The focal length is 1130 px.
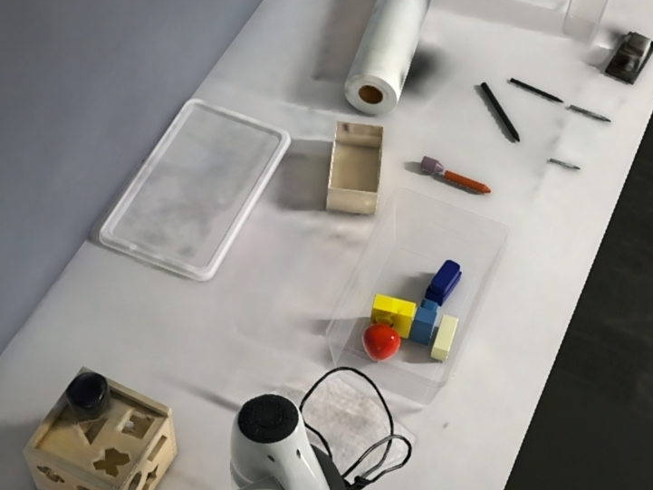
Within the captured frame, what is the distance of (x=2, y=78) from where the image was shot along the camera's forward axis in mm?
1413

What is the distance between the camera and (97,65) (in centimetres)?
163.8

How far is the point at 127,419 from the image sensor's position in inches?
59.44

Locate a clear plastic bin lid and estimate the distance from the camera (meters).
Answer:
(170, 217), 1.864 meters

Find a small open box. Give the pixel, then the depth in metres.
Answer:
[350,148], 1.974 metres

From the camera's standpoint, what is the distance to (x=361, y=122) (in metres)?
2.015

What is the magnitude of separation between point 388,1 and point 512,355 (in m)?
0.713

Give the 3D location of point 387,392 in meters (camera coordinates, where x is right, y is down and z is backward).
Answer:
(0.092, 0.224, -1.703)

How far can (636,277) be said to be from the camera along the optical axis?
3.151 meters

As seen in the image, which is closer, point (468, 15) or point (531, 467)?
point (468, 15)

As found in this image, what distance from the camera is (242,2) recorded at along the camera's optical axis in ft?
6.826

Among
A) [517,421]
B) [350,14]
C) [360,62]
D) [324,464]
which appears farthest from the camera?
[350,14]

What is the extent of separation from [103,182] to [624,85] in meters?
0.982

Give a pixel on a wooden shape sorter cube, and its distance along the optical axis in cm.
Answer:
(81,470), 146.5 cm

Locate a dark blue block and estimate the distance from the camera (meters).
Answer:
(451, 279), 1.773 meters

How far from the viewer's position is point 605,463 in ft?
9.231

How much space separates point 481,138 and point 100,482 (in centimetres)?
93.8

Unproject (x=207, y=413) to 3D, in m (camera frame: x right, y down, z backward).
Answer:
(-0.175, 0.249, -1.667)

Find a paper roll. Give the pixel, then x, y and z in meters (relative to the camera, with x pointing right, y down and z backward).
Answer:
[381,37], at (0.098, -0.368, -2.003)

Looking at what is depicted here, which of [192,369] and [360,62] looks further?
[360,62]

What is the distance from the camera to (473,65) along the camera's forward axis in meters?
2.114

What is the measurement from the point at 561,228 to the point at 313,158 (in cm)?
44.3
